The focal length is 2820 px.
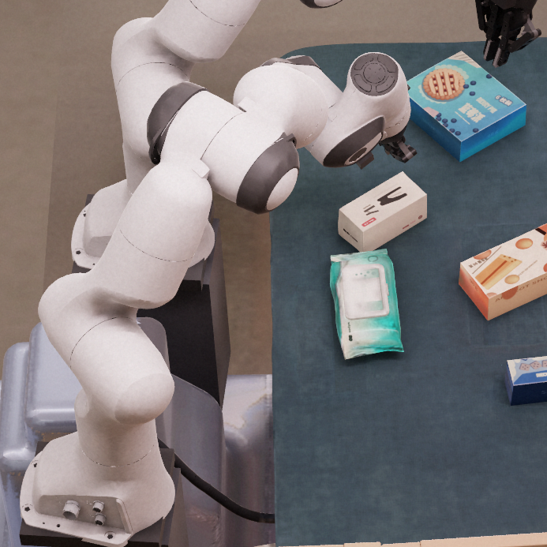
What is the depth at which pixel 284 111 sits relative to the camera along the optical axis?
3774 mm

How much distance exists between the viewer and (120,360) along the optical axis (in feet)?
12.372

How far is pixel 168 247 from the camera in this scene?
3.707m

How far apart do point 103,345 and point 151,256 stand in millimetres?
157

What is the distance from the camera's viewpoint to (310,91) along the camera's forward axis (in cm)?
382.6

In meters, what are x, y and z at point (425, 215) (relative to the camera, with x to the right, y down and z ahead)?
(0.239, -0.091, 4.456)

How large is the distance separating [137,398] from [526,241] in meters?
0.852

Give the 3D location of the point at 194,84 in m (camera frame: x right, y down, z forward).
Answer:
(-0.105, -0.252, 3.773)

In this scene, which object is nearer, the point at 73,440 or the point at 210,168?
the point at 210,168

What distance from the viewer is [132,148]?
4116mm

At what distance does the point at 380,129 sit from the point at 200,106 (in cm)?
44.0

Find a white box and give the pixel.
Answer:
(361,226)

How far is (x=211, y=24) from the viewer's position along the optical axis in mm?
4031

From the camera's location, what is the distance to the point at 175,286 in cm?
376.4

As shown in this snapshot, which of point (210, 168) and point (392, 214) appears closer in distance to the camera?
point (210, 168)

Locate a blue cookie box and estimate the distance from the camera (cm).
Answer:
[469,101], 456.3 cm

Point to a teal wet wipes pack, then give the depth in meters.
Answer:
(376,316), 4.271 meters

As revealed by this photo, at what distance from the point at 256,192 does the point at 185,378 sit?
922 mm

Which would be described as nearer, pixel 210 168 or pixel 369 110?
pixel 210 168

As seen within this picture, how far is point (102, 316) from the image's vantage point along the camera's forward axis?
12.529ft
